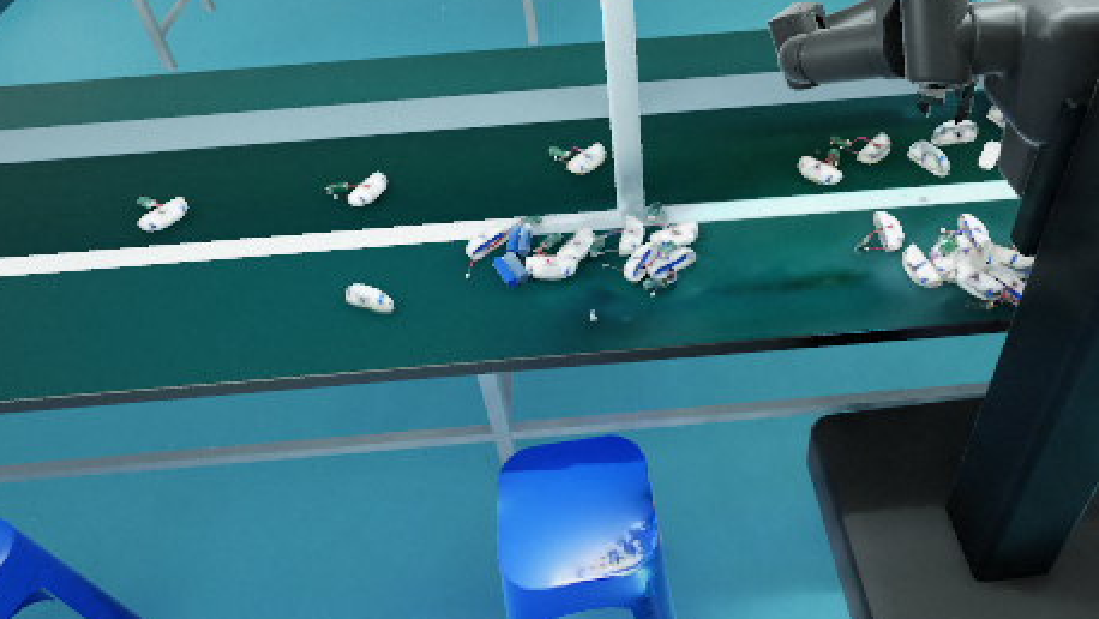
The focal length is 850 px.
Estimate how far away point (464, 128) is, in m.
1.97
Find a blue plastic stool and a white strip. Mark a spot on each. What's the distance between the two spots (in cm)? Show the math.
Blue plastic stool: pixel (548, 509), depth: about 153.4 cm
White strip: pixel (368, 241), depth: about 169.1 cm
Offset across the image: about 60.4 cm
Depth offset = 169.1 - 153.4 = 15.7 cm
Straight-line distance = sqrt(offset across the image^2 + depth offset^2) = sqrt(60.4^2 + 15.7^2) = 62.4 cm
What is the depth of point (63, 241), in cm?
173.0
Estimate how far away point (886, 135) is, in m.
1.87
